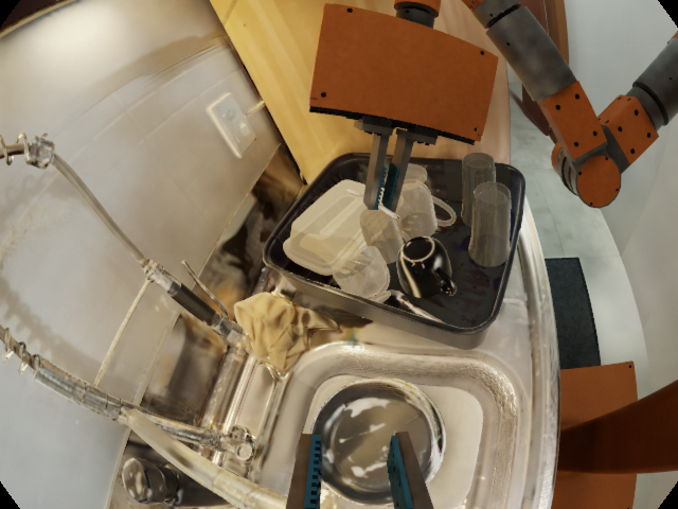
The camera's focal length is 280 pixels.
I'd like the distance from the camera to the tap at (182, 456). Measure in mm.
=> about 159 mm
Find the depth of the clear drinking glass at (495, 227). Measure in mm.
=> about 338 mm
The spot at (355, 163) is further than the beige cloth at (296, 325) by how much in mm?
=> about 108 mm
If you stretched a string from the beige cloth at (296, 325) straight to the black mug at (426, 258), how long would it be in mm?
=> about 250 mm
